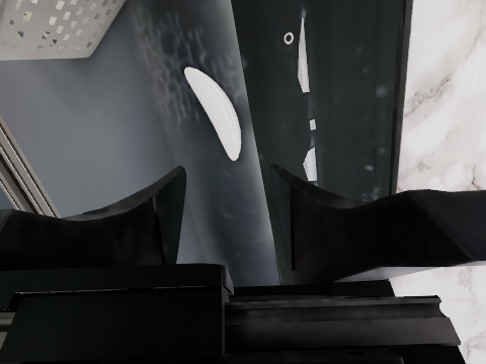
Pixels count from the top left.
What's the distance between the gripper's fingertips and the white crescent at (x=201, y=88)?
12.4 cm

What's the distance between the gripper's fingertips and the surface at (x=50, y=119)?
33.5 cm

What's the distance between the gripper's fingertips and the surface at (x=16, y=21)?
20.5 cm

